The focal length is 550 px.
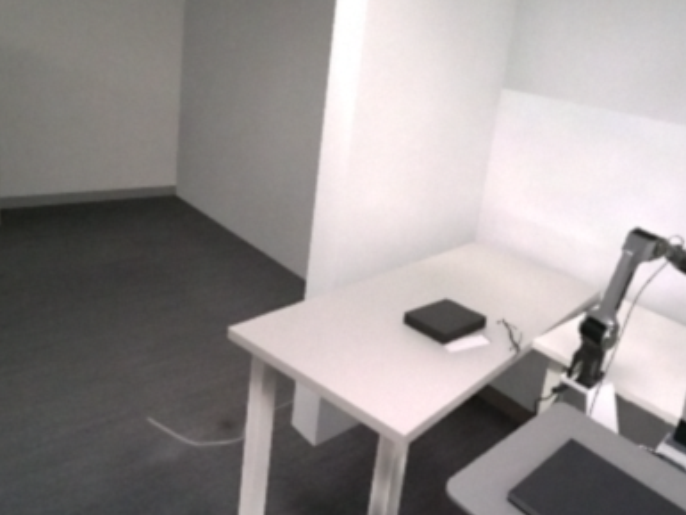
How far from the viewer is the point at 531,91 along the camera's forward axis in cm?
212.6

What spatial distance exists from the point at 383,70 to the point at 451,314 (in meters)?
0.858

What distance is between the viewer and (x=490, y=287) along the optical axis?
2.008 m

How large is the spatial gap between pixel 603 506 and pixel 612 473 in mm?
97

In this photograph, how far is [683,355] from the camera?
1.606 metres

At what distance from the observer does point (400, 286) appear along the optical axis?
1986 mm

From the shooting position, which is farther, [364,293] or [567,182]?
[567,182]

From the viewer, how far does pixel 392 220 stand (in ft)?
7.019

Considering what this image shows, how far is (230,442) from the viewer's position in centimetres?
235.2

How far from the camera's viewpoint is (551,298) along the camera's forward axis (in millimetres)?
1943

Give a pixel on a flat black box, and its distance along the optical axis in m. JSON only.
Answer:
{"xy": [442, 328], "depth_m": 1.612}

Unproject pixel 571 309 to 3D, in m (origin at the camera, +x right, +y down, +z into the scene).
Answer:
(0.822, 0.186, 1.867)

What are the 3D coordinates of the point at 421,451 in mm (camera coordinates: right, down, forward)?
(346, 765, 2317)

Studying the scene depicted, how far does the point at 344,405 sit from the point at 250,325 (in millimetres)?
433

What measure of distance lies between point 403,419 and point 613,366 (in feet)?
2.249

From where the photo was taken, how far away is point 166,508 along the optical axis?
2078 mm
